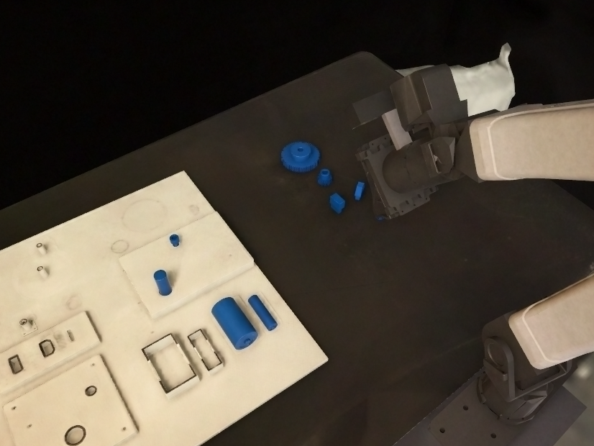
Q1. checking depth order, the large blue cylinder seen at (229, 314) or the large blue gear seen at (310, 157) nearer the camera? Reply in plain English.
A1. The large blue cylinder is closer.

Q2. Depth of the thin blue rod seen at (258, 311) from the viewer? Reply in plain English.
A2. Around 0.646 metres.

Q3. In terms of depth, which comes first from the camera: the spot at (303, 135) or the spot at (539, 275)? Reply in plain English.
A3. The spot at (539, 275) sits closer.

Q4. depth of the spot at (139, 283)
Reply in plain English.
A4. It's about 0.670 metres away.

